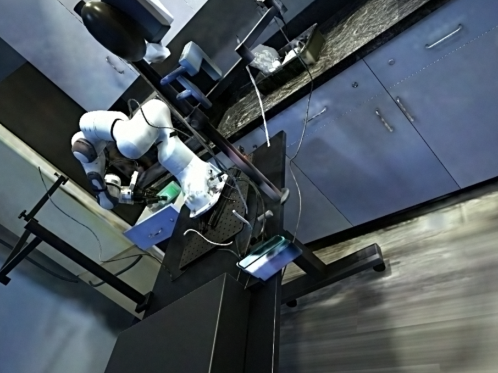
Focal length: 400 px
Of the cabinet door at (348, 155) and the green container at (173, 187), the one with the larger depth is the green container.
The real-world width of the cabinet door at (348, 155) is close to fifty centimetres.
